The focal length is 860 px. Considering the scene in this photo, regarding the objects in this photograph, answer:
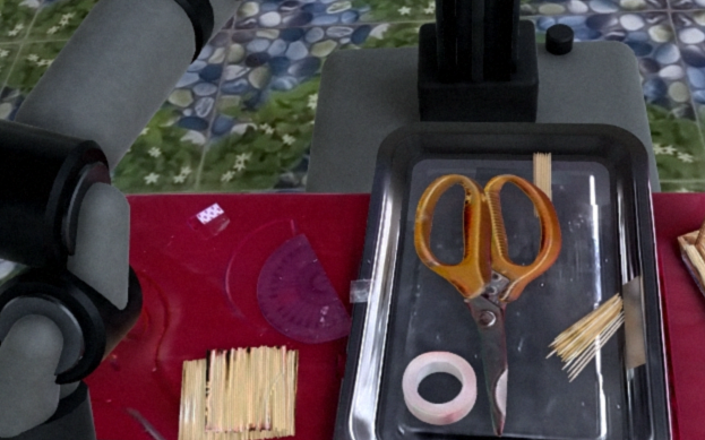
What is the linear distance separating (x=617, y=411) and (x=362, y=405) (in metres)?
0.17

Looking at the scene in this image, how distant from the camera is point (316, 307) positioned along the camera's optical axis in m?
0.64

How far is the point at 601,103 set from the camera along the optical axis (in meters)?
1.18

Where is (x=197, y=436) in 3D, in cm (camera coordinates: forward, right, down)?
(58.8, -10.6, 14.7)

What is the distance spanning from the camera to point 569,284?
24.66 inches

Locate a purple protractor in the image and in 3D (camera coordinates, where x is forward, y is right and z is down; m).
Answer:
(317,309), at (0.639, -0.026, 0.066)

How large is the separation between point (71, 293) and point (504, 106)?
32.77 inches

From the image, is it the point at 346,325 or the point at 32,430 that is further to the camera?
the point at 346,325

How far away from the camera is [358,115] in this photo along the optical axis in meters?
1.22

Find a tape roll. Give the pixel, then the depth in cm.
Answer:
[424, 363], 58.3 cm

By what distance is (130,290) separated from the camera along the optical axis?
1.411 feet

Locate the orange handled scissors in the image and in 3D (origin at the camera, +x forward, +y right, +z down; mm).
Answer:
(493,247), at (640, 106, 20)

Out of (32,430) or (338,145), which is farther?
(338,145)

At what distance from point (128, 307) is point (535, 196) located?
352 millimetres

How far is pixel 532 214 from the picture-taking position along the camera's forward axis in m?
0.67

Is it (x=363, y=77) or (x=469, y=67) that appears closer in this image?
(x=469, y=67)

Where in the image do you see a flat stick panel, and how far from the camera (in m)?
(189, 404), 0.603 m

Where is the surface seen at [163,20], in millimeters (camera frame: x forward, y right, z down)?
(479, -104, -110)

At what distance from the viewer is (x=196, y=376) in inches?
24.25

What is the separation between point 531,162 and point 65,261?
417 millimetres

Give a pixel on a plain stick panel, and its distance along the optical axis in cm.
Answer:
[263,396], 59.7 cm

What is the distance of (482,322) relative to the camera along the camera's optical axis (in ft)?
1.98
